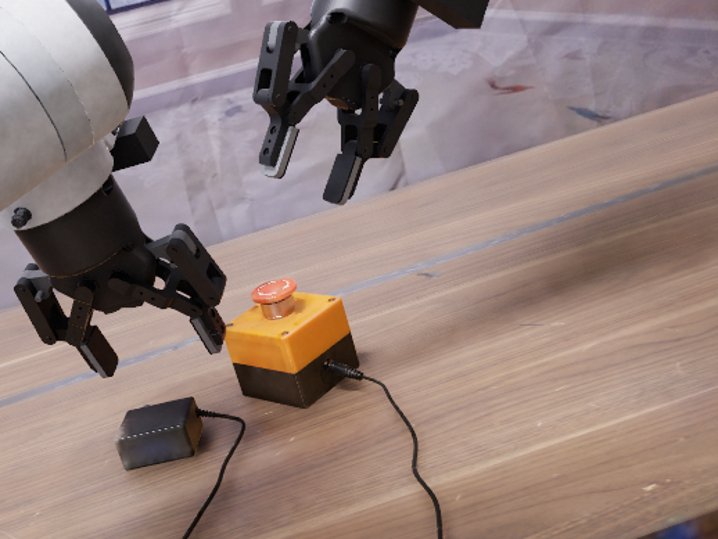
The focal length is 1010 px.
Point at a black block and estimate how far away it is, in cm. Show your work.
Location: (155, 441)
Edge pixels: (113, 442), (202, 424)
Apparent span = sqrt((202 - 113)**2 + (442 - 424)**2) = 91 px
Real span ~ 7.0 cm
Distance from the camera = focal length * real span / apparent span = 1010 * 7.0 / 91 = 77.7 cm
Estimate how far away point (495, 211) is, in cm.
110.4
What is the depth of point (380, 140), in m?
0.763
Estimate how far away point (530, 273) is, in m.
0.928
